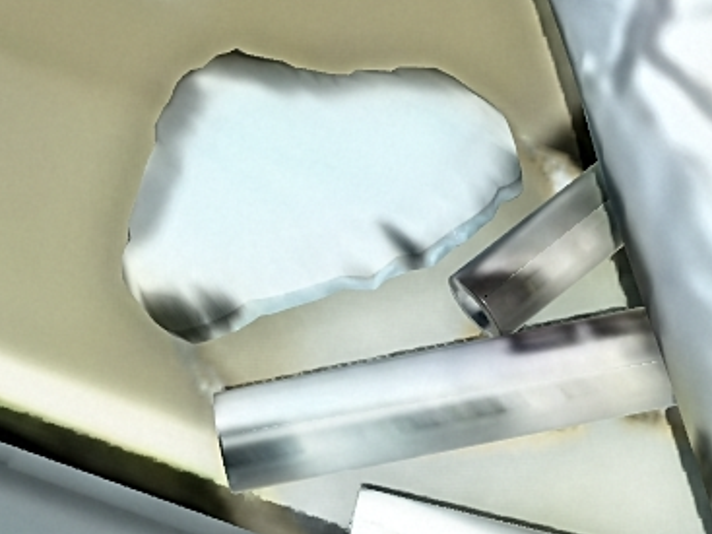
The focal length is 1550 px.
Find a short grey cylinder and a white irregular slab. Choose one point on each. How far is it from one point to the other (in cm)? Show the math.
Short grey cylinder: at (546, 251), depth ~ 25.4 cm
White irregular slab: at (227, 200), depth ~ 25.7 cm
Gap across the image ~ 5.3 cm
Depth gap = 25.7 - 25.4 = 0.3 cm
Distance = sqrt(gap across the image**2 + depth gap**2) = sqrt(5.3**2 + 0.3**2) = 5.3 cm
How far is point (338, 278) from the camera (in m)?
0.255
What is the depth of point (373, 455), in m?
0.243
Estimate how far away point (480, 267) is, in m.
0.255
